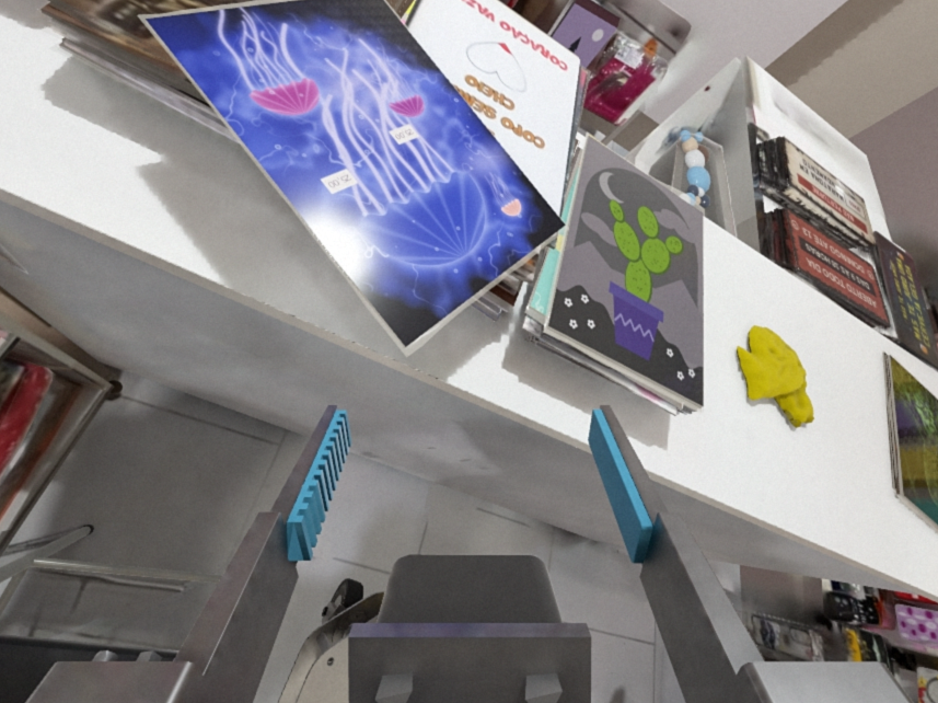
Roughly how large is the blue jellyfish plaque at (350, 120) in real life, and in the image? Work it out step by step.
True size ≈ 29.7 cm
Opposite edges: (255, 0), (486, 291)
Size in the image = √((486 − 255)² + (291 − 0)²) = 372 px
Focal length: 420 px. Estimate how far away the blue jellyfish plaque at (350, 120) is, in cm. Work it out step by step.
Depth = focal length × true size ÷ size in the image = 420 × 29.7 ÷ 372 = 33.5 cm
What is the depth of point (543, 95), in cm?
45.8
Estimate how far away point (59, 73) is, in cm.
35.6
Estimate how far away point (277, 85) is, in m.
0.31
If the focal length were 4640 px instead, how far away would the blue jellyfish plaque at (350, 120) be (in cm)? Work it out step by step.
Depth = focal length × true size ÷ size in the image = 4640 × 29.7 ÷ 372 = 370.5 cm
